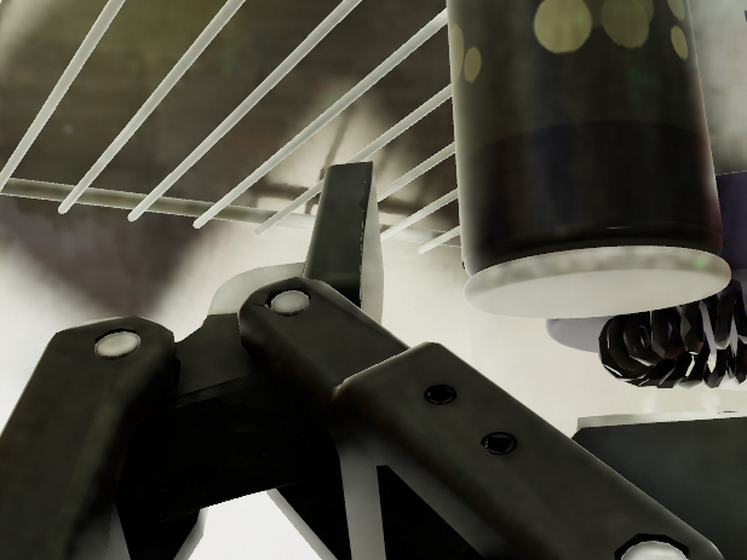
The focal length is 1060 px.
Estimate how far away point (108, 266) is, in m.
0.418
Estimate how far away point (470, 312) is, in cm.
50.4
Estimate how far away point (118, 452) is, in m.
0.102
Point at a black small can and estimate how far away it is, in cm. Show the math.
Position in the image: (566, 94)
Edge pixels: (449, 51), (691, 14)
Size in pixels = √((691 - 449)² + (51 - 14)²) = 245 px
Physical size ≈ 3.9 cm
Depth = focal length · physical size / size in pixels = 1060 · 3.9 / 245 = 16.9 cm
